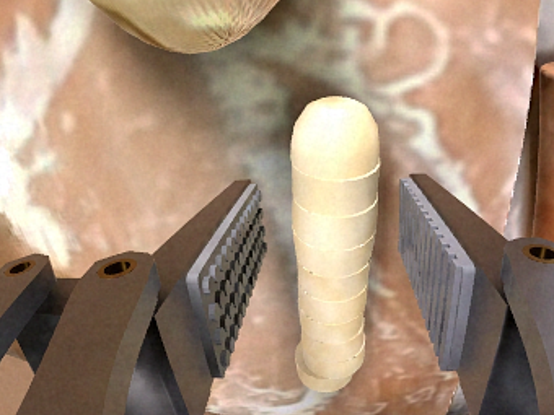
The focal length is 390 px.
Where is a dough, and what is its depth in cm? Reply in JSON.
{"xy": [334, 235], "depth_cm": 10.7}
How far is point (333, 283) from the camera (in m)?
0.119
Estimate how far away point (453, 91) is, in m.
0.109
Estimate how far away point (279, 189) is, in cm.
12.5
